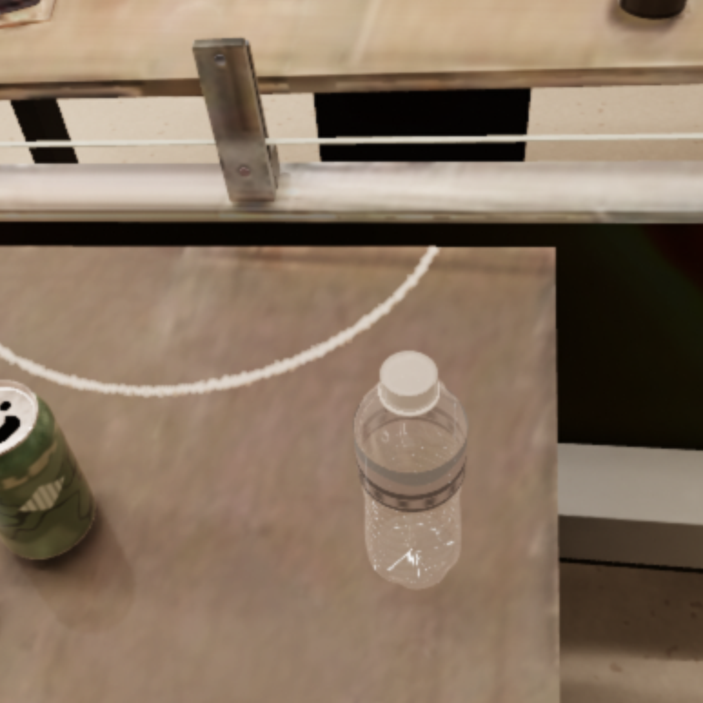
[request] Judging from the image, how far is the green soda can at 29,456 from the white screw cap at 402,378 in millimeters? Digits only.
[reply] 234
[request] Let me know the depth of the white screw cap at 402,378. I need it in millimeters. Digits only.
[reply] 466
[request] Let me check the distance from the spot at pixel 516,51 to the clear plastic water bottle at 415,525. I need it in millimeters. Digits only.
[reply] 757
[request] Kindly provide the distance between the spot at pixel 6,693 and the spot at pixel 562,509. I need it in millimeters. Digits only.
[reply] 708
